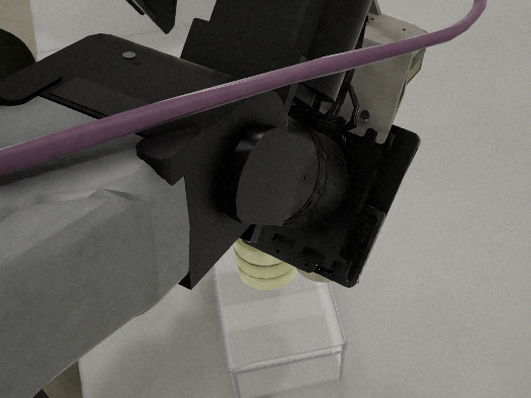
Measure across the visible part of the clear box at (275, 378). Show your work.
Physical size ≈ 9.8 cm
Endpoints: (233, 387), (343, 365)
Size in the image = √((343 - 233)² + (387 - 365)²) = 112 px
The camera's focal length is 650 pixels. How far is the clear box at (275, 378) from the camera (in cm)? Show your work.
Distance from the camera = focal length × physical size / size in the image = 650 × 9.8 / 112 = 56.9 cm
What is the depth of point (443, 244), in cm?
69.5
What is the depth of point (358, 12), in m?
0.281
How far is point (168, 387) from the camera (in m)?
0.589
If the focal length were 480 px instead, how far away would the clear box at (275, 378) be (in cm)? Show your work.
Distance from the camera = focal length × physical size / size in the image = 480 × 9.8 / 112 = 42.0 cm
